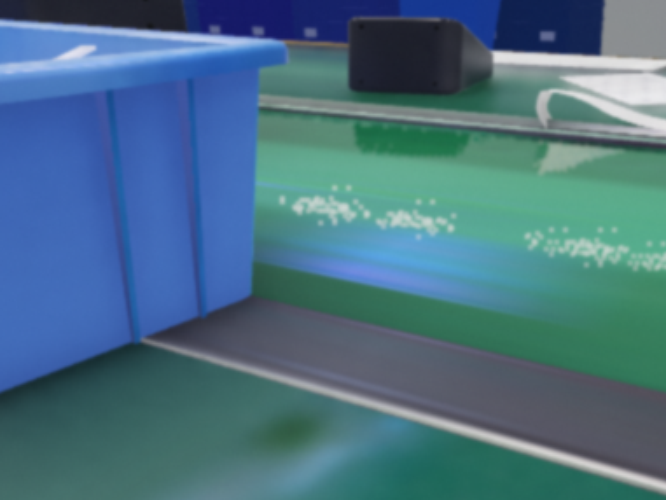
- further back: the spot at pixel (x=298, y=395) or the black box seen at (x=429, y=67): black box seen at (x=429, y=67)
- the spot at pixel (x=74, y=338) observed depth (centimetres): 22
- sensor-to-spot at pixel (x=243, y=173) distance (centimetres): 24
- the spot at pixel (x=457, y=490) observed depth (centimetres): 15
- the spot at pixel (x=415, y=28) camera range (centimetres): 70
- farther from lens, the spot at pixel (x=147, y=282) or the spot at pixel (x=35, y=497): spot at pixel (x=147, y=282)
